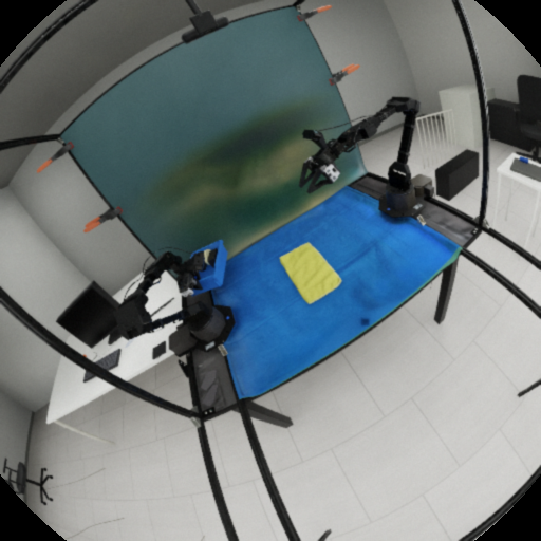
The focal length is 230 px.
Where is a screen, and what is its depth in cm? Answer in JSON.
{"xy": [92, 325], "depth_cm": 112.6}
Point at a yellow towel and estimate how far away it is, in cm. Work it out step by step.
Location: (312, 267)
Edge pixels: (292, 282), (326, 261)
Apparent size = sqrt((326 - 292)**2 + (282 - 261)**2) = 40 px
Physical size ~ 15.1 cm
Distance = focal length * physical size / apparent size = 230 * 15.1 / 40 = 86.8 cm
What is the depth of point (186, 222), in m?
1.020
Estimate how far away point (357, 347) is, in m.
1.306
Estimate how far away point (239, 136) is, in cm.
88.7
